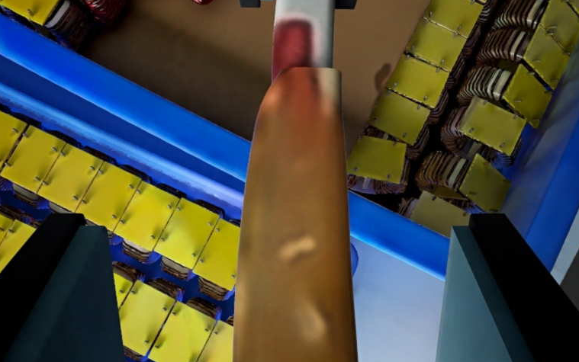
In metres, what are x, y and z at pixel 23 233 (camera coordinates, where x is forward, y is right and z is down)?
(0.272, -0.109, 0.022)

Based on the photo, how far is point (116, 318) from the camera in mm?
84

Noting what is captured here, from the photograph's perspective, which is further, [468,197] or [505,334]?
[468,197]

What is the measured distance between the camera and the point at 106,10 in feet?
0.875

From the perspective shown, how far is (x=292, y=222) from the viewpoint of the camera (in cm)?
12.2

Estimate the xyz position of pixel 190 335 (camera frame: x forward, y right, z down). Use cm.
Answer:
(26.2, -3.9, 6.1)

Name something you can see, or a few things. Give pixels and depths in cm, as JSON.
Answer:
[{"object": "toroid", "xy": [61, 199], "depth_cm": 27.6}, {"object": "blue tray", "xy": [205, 138], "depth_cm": 24.1}]

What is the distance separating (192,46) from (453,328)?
227mm

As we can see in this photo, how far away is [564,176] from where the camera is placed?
9.33 inches

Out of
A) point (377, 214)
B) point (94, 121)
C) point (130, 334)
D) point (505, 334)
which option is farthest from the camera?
point (94, 121)

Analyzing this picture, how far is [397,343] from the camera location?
0.979ft

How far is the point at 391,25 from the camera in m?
0.286

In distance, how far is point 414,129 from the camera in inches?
11.14

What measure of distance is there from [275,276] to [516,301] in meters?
0.061

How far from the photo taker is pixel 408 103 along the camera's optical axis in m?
0.286

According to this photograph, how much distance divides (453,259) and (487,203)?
0.211 metres

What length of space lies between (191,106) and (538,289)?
8.85 inches

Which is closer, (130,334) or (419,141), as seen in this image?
(130,334)
